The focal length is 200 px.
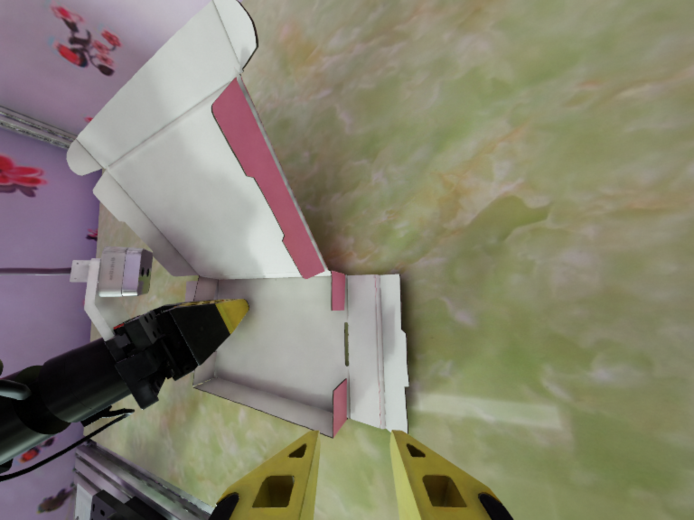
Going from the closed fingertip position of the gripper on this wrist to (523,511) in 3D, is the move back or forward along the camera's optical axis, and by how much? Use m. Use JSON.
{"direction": "forward", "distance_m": 0.034}

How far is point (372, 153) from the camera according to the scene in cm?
19.6

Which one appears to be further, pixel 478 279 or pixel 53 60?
pixel 53 60

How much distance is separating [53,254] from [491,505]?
85.2 cm

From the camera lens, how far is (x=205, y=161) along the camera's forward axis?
14.6 cm

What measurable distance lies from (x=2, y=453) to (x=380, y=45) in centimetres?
43.8

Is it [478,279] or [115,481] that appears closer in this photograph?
[478,279]

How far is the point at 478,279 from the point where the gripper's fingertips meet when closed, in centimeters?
12.6

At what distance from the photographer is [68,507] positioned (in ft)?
1.462

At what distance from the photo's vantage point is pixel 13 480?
39.8 centimetres

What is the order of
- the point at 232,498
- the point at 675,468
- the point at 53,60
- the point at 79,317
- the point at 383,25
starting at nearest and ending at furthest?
the point at 232,498, the point at 675,468, the point at 383,25, the point at 53,60, the point at 79,317

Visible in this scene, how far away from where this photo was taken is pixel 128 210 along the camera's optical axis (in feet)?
0.681

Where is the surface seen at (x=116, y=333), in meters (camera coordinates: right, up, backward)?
(-0.190, -0.061, -0.167)

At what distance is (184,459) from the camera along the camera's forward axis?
28.3cm

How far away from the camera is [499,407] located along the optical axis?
0.138 metres

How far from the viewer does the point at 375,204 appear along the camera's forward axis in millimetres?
190

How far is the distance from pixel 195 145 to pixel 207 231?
80mm

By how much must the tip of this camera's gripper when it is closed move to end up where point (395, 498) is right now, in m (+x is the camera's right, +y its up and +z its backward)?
(0.035, -0.110, -0.067)

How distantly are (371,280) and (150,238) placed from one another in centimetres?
24.5

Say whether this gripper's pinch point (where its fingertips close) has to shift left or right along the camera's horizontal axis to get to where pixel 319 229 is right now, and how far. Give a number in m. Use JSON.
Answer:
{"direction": "left", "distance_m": 0.033}

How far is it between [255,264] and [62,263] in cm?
66.1

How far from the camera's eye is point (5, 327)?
41.6 centimetres

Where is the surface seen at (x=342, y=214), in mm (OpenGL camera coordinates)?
(-4, 46, -205)

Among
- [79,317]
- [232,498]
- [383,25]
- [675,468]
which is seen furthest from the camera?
[79,317]

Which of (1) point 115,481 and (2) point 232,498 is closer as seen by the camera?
(2) point 232,498

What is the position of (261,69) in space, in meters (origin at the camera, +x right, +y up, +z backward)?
(-0.119, 0.266, -0.283)

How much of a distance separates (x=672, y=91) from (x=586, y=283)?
11.7 cm
